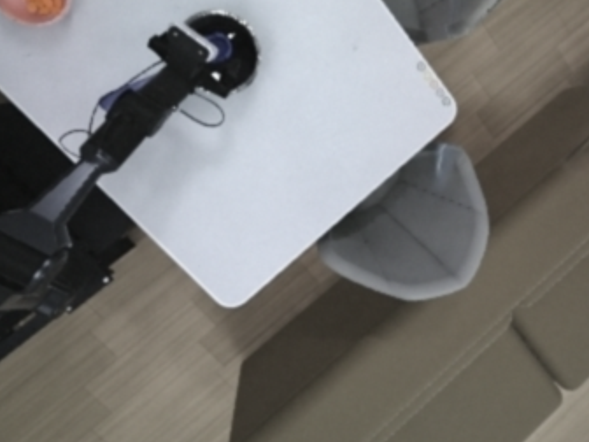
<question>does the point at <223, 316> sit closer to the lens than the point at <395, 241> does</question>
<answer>No</answer>
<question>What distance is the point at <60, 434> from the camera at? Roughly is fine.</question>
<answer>Somewhere near 2.0 metres.</answer>
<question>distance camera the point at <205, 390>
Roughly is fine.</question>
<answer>Roughly 2.0 metres from the viewpoint.</answer>
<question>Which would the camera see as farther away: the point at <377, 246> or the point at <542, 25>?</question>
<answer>I'd go with the point at <542, 25>.</answer>
